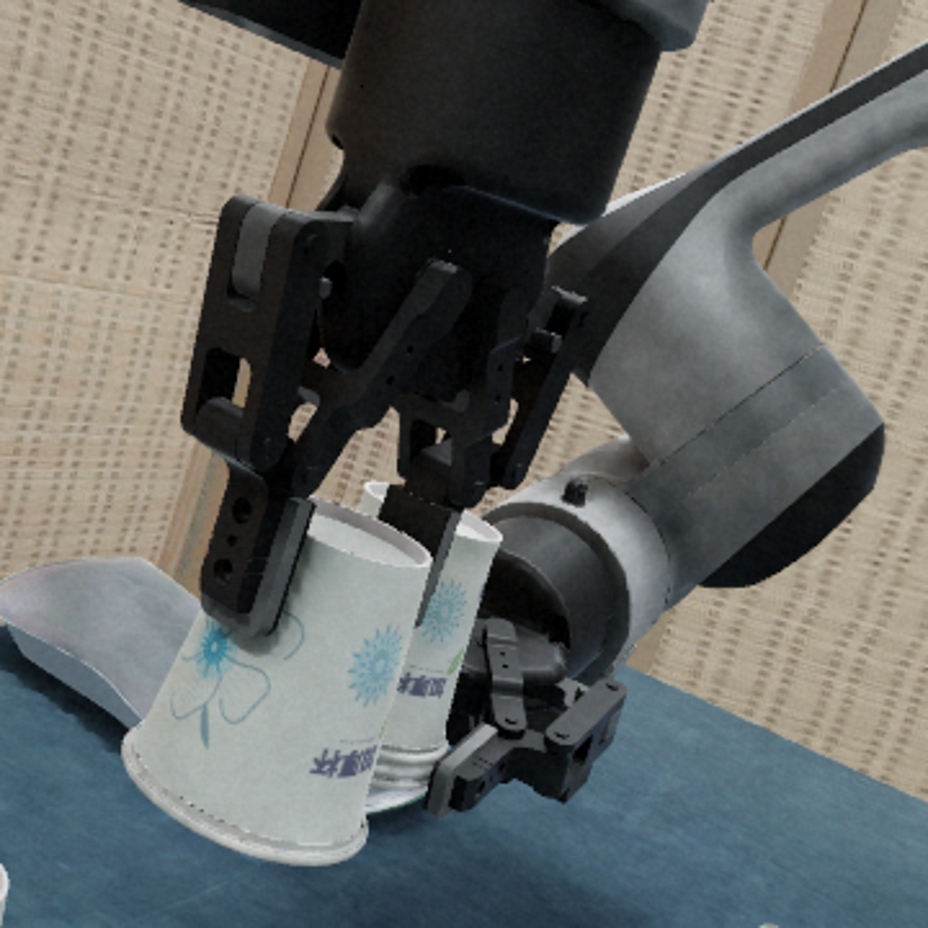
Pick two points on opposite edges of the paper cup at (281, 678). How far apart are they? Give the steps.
Actual size ≈ 10.1 cm
Opposite edges: (225, 847), (339, 505)
Size in the image = √((339 − 225)² + (847 − 505)²) = 360 px
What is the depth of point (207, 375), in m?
0.351
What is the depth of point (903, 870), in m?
1.017
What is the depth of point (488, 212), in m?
0.376
